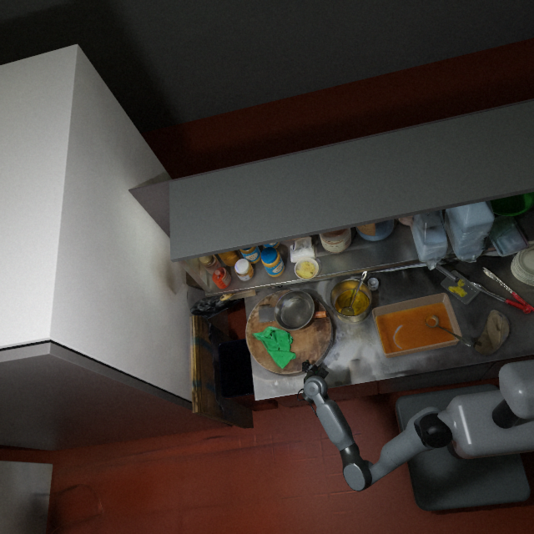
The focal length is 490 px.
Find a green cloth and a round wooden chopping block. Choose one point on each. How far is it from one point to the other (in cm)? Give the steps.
Green cloth: at (283, 355), depth ≈ 234.4 cm
Round wooden chopping block: at (320, 335), depth ≈ 235.1 cm
Difference in the image plane ≈ 20.4 cm
Depth difference = 235.1 − 234.4 = 0.7 cm
Total distance = √(difference in the image plane² + depth difference²) = √(20.4² + 0.7²) = 20.4 cm
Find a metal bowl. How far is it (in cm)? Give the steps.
Location: (294, 303)
Edges: (279, 325), (309, 294)
Span in the image = √((309 − 279)² + (325 − 294)²) = 43 px
Real span ≈ 20.7 cm
Distance from the camera = focal length × real span / span in the image = 490 × 20.7 / 43 = 235.9 cm
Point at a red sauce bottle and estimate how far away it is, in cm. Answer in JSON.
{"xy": [219, 276], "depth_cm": 226.0}
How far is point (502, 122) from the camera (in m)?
1.890
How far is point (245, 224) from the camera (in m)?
1.960
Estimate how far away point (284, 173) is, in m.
2.018
